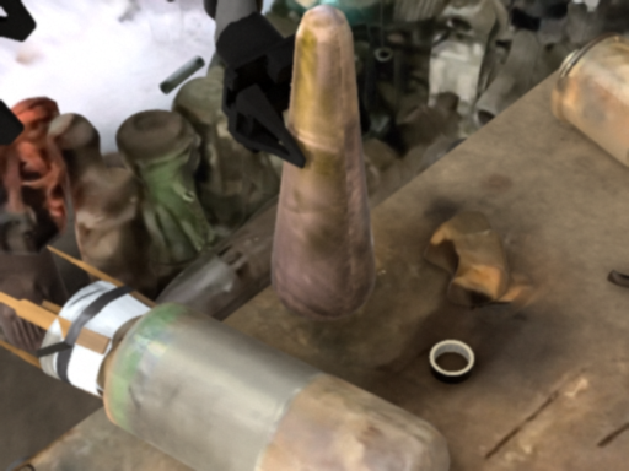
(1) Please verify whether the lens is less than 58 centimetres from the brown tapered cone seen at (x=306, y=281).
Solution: Nope.
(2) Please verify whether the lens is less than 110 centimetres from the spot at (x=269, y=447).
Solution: Yep.
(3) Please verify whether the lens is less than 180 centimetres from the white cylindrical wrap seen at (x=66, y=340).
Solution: Yep.
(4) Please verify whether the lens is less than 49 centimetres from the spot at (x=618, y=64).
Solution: Nope.
